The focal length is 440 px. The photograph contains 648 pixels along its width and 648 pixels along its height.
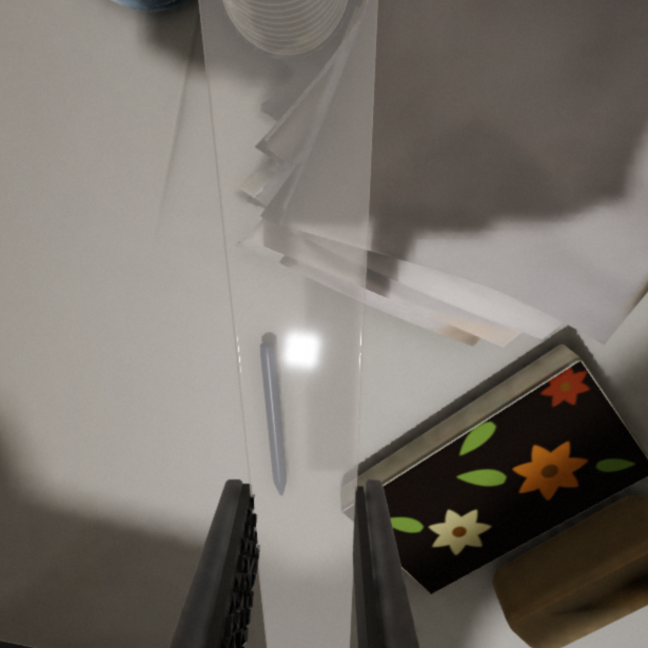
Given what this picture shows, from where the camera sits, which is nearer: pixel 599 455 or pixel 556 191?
pixel 556 191

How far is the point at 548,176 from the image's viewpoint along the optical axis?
0.401 ft

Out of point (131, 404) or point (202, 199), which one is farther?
point (131, 404)

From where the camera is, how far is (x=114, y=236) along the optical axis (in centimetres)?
20.5

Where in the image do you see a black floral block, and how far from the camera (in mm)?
[580, 447], 228 mm

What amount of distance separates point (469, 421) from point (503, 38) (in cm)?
17.4

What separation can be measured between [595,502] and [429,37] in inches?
9.87

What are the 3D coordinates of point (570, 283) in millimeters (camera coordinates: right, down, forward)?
(78, -13, 137)

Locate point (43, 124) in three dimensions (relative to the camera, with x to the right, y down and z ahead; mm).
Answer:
(-120, -85, 187)

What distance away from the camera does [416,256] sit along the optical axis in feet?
0.44

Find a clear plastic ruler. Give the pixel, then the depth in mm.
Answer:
(292, 407), 91 mm

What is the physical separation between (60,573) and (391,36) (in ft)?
1.16

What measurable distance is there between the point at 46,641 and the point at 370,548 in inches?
13.94

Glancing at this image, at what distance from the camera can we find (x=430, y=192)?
12.5cm

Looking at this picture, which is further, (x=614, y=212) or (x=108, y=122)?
(x=108, y=122)

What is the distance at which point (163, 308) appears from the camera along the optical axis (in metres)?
0.22

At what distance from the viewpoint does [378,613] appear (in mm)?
77

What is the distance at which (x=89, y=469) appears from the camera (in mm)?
255

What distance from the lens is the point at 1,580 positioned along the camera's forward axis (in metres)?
0.29
